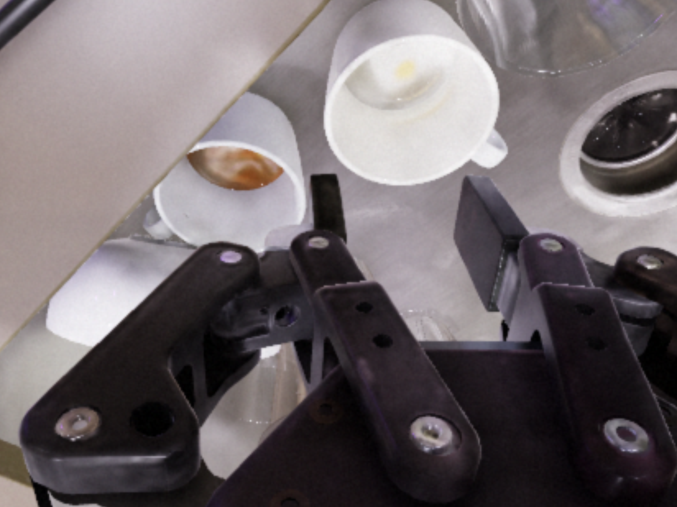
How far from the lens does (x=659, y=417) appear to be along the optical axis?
0.265 ft

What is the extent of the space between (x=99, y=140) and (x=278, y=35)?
0.223ft

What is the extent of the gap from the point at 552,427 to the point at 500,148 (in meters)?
0.280

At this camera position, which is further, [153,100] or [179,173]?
[179,173]

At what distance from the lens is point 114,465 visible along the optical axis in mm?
77

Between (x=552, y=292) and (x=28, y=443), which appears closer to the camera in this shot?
(x=28, y=443)

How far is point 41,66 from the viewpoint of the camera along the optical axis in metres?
0.165

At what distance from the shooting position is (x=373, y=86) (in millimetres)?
365

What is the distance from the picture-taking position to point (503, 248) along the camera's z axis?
0.138 m

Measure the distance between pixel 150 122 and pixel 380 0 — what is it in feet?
0.641

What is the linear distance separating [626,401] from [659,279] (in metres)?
0.046

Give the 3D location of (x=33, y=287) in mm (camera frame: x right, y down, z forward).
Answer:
(-122, 14, 230)

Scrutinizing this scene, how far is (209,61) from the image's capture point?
164 millimetres

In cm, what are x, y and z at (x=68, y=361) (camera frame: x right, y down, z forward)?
(-19.4, 7.8, 41.4)

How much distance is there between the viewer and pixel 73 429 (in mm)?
78

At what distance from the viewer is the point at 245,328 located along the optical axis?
126 mm

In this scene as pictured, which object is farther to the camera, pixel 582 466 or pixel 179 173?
pixel 179 173

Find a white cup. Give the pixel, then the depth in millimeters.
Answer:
[386,107], 374 millimeters
